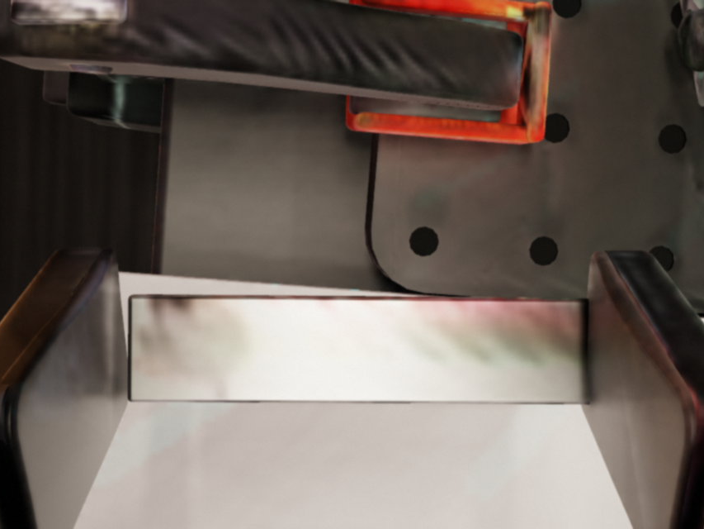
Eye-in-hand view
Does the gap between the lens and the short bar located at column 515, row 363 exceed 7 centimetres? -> yep
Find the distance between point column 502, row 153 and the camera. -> Roughly 19.8 centimetres from the viewpoint.
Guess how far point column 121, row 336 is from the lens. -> 12.1 centimetres from the camera.
